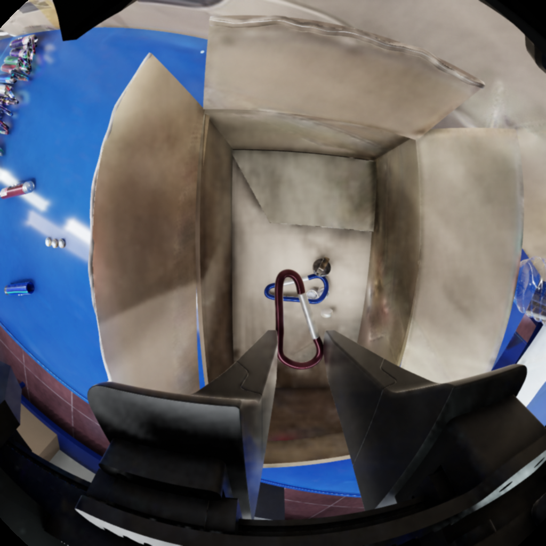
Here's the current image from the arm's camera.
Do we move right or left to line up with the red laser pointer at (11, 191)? left
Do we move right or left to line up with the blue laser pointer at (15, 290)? left
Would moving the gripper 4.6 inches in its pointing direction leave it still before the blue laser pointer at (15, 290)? no
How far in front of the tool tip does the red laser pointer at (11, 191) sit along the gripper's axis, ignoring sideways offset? about 0.075 metres
